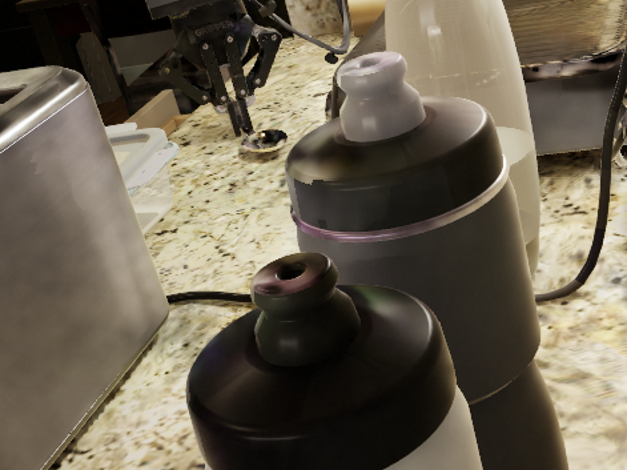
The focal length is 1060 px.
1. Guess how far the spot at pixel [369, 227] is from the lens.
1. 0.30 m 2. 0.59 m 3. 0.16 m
1
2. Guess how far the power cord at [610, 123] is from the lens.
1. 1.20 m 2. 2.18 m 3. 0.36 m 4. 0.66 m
4
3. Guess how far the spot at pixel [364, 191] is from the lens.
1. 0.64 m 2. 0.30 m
2
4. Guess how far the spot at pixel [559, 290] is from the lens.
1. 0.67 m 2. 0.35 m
1
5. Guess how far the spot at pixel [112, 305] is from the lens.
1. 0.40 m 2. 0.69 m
2
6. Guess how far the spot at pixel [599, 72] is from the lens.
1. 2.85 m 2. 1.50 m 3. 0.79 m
3
